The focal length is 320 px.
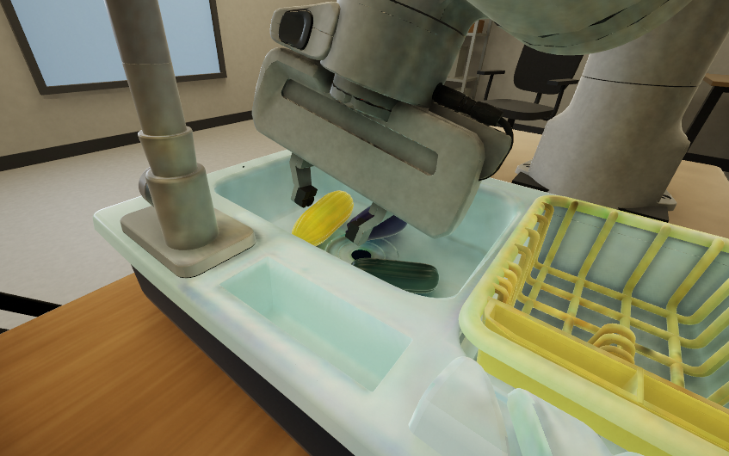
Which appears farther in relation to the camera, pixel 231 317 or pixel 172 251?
pixel 172 251

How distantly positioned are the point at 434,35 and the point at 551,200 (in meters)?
0.15

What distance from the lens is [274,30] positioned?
23.3 centimetres

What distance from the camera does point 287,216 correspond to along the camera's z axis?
33.8 centimetres

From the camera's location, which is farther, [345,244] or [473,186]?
[345,244]

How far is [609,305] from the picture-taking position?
9.81 inches

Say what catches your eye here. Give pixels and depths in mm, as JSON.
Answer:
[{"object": "yellow corn", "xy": [318, 221], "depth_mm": 276}, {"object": "yellow dish rack", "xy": [546, 356], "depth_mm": 132}, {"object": "grey faucet spout", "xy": [141, 36], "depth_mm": 122}]

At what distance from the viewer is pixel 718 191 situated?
582 millimetres

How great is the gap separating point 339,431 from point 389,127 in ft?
0.59

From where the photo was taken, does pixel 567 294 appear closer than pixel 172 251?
No

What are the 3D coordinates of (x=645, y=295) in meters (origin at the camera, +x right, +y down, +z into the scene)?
(0.203, 0.049, 0.250)

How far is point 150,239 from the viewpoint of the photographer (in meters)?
0.17

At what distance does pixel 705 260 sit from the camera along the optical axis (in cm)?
22.1

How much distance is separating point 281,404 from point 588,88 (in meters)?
0.47

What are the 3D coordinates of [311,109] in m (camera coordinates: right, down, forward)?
(-0.044, -0.094, 0.254)

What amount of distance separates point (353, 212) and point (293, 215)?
6.5cm

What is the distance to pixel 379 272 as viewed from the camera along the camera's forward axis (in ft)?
0.77

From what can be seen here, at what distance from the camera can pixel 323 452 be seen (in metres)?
0.14
